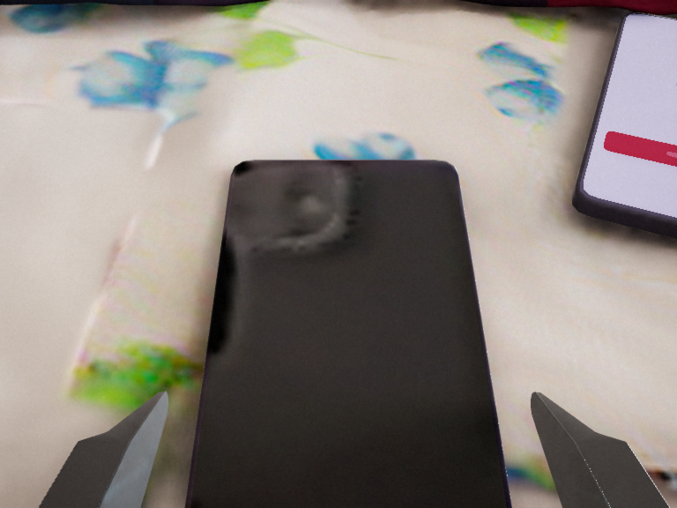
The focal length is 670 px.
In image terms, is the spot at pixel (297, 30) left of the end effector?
Yes
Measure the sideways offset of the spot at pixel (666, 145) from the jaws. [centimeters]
Right: 13.1cm
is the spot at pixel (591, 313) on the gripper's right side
Yes
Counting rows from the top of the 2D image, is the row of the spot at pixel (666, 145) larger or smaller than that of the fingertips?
Smaller
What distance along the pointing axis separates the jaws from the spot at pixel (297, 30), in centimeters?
16.7cm
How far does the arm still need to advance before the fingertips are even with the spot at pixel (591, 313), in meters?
0.037m
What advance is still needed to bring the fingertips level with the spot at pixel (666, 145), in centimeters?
9.4cm
